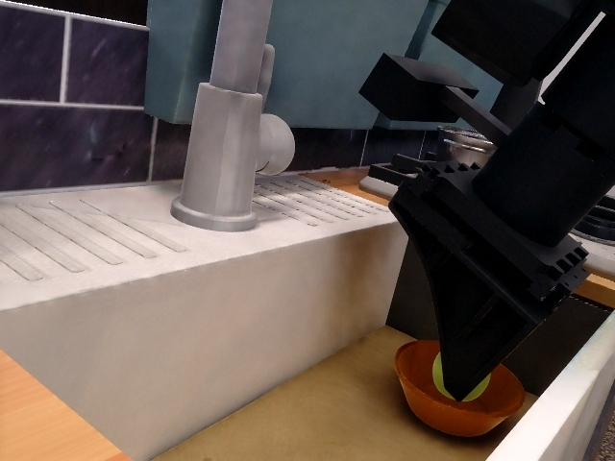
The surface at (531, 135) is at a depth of 298 mm.
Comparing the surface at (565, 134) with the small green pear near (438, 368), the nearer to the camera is the surface at (565, 134).
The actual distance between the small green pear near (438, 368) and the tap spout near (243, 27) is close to 220 mm.
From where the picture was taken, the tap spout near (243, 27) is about 311 mm away.
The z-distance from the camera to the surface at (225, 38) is 315 mm.
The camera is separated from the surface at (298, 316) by 368 mm.
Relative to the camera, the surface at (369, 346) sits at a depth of 442 mm.
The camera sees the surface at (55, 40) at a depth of 310 mm.
